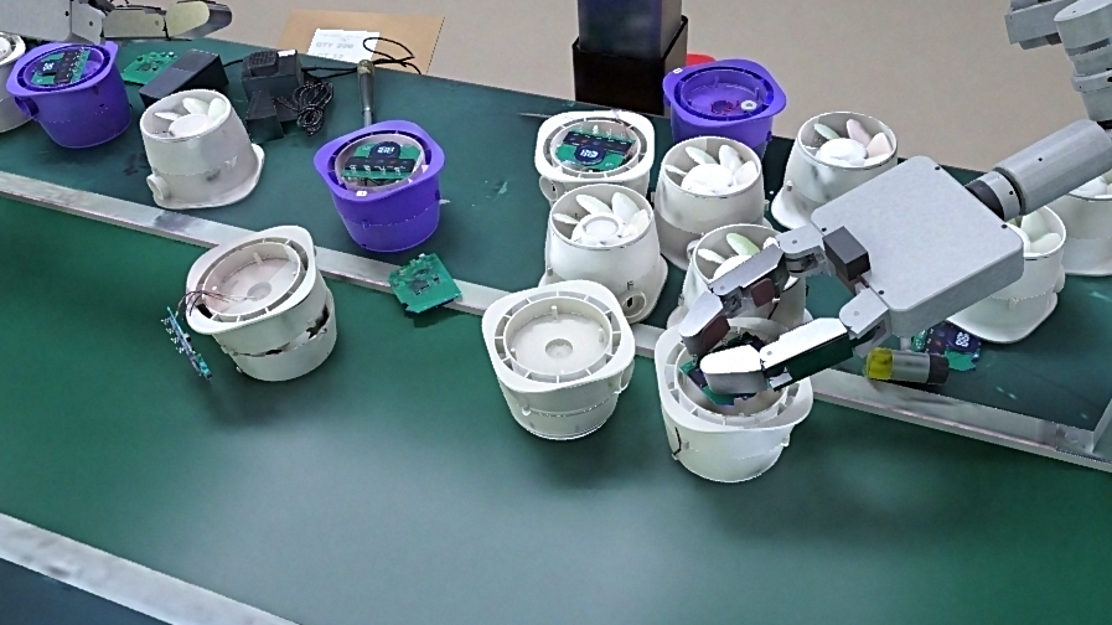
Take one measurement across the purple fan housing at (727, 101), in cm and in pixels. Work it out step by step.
Real span ≈ 15.9 cm
Edges: (663, 96), (784, 107)
Span in pixels = √((784 - 663)² + (107 - 96)²) = 121 px
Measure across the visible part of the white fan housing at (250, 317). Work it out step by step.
Real span ≈ 16.0 cm
Edges: (225, 243), (271, 380)
Span in pixels = √((271 - 225)² + (380 - 243)²) = 145 px
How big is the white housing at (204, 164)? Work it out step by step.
Real span ≈ 16.1 cm
Edges: (196, 90), (210, 206)
Span in pixels = √((210 - 196)² + (206 - 90)²) = 117 px
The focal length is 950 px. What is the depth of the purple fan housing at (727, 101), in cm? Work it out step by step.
Depth = focal length × real span / span in pixels = 950 × 15.9 / 121 = 124.8 cm
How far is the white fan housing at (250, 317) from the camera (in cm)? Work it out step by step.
Depth = focal length × real span / span in pixels = 950 × 16.0 / 145 = 104.8 cm
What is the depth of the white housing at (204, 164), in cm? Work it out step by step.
Depth = focal length × real span / span in pixels = 950 × 16.1 / 117 = 130.7 cm
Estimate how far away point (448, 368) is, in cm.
104.5
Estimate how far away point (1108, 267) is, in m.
1.080
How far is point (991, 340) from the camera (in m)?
1.007
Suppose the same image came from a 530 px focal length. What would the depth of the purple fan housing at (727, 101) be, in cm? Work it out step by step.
Depth = focal length × real span / span in pixels = 530 × 15.9 / 121 = 69.6 cm
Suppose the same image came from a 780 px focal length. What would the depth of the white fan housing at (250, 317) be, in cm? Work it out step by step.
Depth = focal length × real span / span in pixels = 780 × 16.0 / 145 = 86.1 cm
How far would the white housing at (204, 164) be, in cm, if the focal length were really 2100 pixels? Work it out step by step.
Depth = focal length × real span / span in pixels = 2100 × 16.1 / 117 = 289.0 cm
